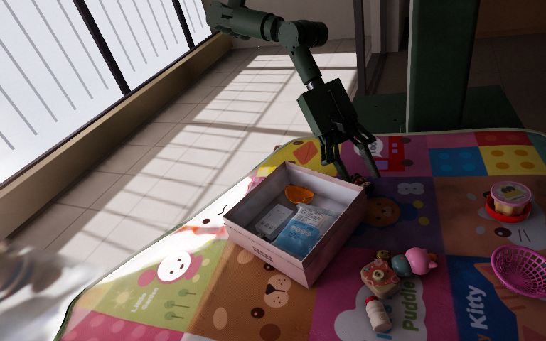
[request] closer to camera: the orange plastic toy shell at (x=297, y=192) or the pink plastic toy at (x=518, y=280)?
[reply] The pink plastic toy
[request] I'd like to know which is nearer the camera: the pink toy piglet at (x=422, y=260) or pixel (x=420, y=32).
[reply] The pink toy piglet at (x=422, y=260)
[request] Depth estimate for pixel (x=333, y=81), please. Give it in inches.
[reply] 26.5 inches
